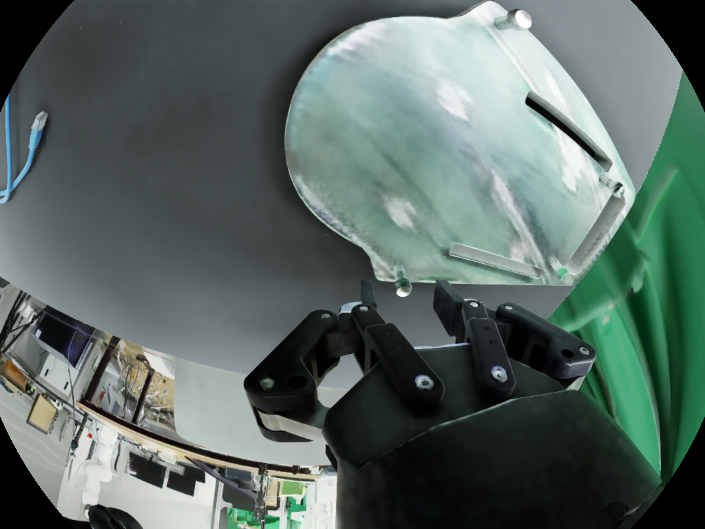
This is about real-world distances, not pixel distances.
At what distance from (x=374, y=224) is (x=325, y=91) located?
8.0cm

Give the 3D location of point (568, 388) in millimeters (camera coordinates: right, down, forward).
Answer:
(83, 48, 70)

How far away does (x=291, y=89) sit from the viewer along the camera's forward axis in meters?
0.12

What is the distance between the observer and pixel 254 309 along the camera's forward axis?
0.763ft

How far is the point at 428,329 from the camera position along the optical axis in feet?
0.85

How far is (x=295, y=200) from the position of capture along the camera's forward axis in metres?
0.17

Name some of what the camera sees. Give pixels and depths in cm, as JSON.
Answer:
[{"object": "pale board", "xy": [403, 131], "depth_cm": 11.9}]

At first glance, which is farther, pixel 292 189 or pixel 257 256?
pixel 257 256

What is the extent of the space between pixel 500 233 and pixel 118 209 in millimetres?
297

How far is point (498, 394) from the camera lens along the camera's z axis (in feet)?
0.21

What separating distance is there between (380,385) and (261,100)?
0.491 feet

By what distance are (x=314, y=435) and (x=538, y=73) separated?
7.61 inches

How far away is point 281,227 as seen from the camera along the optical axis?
0.583 ft

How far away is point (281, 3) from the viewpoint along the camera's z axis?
0.282 ft

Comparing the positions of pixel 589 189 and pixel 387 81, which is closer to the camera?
pixel 387 81

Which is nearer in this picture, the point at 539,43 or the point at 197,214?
the point at 539,43

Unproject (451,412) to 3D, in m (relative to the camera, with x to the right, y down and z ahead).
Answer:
(0.028, 0.042, 0.064)

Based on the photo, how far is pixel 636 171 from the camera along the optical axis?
134 mm
